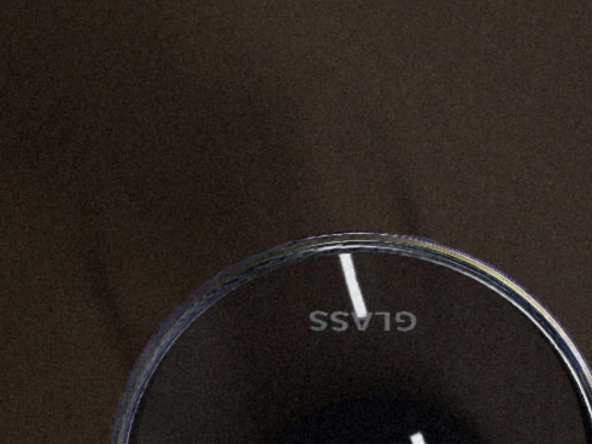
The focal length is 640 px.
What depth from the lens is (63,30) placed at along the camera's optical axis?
14.11 inches

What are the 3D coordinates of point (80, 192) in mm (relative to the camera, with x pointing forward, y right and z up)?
(363, -115, 15)

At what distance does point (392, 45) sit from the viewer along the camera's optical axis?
0.34 meters

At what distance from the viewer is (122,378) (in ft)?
1.21

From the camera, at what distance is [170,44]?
0.35 meters

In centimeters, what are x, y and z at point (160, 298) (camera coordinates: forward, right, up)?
(36.3, -7.3, -4.3)

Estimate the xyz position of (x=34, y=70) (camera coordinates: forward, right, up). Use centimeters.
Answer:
(36.1, -13.6, 7.9)

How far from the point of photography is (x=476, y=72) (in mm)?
339

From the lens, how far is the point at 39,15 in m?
0.36

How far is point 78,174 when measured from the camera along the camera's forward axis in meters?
0.36

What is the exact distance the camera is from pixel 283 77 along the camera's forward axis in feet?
1.15

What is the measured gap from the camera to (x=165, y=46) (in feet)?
1.16
